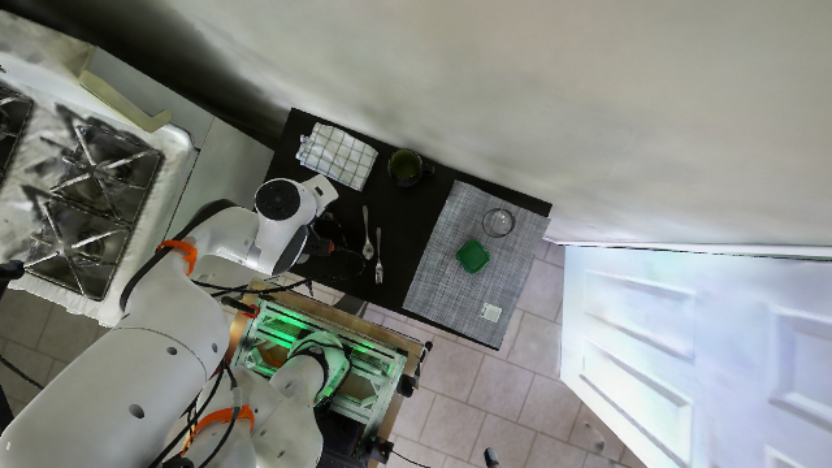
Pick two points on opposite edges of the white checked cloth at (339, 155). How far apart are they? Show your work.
Actual size ~ 25.2 cm
Endpoints: (300, 137), (371, 170)
Size in pixels = sqrt((371 - 300)**2 + (170 - 137)**2) = 78 px
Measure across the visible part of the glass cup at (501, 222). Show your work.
Actual size ~ 10.0 cm
Endpoints: (482, 222), (516, 222)
Size in pixels = 516 - 482 = 34 px
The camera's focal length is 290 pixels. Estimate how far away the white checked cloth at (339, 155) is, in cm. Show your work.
Distance = focal length * actual size / size in pixels = 290 * 25.2 / 78 = 93.7 cm
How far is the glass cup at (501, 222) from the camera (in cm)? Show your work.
Distance = focal length * actual size / size in pixels = 290 * 10.0 / 34 = 85.3 cm
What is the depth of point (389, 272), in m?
0.935
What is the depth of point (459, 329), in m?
0.928
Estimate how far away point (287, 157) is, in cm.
94.4
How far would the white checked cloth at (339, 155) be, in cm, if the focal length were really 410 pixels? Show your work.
Distance = focal length * actual size / size in pixels = 410 * 25.2 / 78 = 132.5 cm
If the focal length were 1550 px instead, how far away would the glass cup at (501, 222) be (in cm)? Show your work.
Distance = focal length * actual size / size in pixels = 1550 * 10.0 / 34 = 455.9 cm
